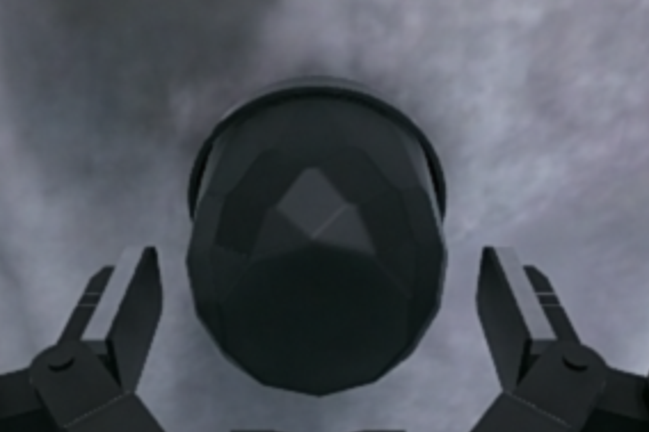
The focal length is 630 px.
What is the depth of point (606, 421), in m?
0.12
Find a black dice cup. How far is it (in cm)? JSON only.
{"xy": [353, 190], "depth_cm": 15.1}
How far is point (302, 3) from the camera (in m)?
0.19
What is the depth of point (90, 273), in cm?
23.1
